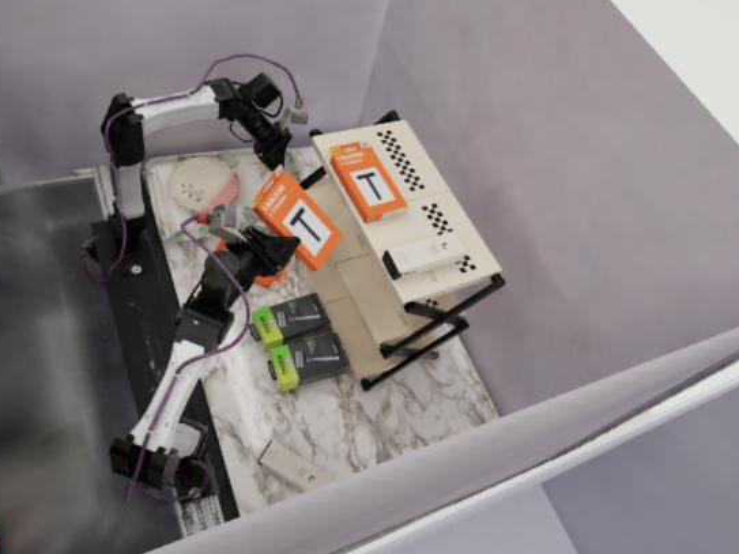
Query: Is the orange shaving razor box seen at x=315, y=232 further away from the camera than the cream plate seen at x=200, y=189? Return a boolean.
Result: false
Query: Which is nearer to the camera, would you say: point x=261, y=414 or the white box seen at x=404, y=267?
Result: the white box seen at x=404, y=267
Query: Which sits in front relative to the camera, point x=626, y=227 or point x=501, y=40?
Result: point x=626, y=227
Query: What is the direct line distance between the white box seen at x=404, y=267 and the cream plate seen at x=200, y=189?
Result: approx. 82.6 cm
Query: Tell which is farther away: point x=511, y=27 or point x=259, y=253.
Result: point x=511, y=27
